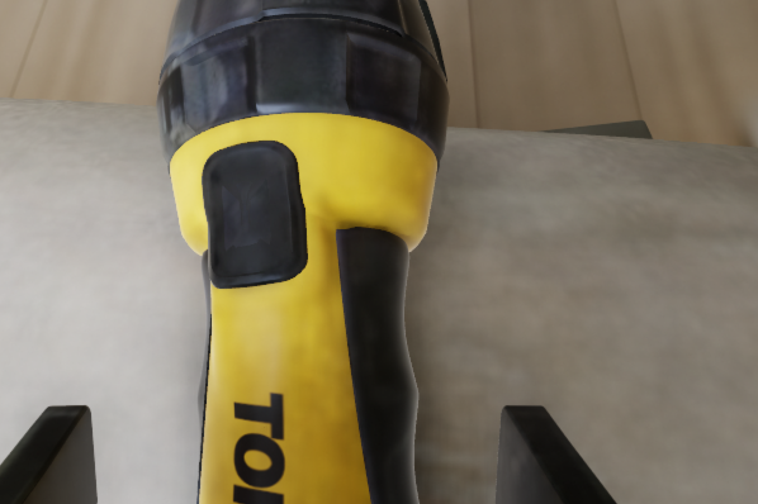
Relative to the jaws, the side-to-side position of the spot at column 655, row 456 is 8.2cm to the right.
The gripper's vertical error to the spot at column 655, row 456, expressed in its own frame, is 1.8cm down.
